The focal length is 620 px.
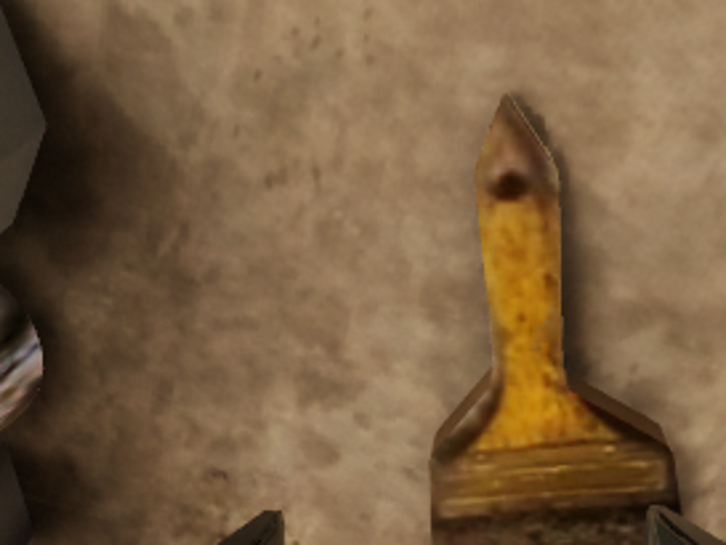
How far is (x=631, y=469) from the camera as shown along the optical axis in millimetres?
233

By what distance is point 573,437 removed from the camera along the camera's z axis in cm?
23.3

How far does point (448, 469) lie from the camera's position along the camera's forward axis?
0.823ft

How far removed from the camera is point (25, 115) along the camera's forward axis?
9.55 inches

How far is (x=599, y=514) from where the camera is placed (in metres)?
0.24

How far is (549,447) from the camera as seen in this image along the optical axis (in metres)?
0.24

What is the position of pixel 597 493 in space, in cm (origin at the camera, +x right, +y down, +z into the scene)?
(9.5, 8.4, 24.0)

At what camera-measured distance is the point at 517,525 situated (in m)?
0.25

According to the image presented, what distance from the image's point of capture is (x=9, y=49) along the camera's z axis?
0.24 m

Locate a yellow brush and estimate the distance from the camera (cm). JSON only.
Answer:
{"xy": [551, 429], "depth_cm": 23.4}
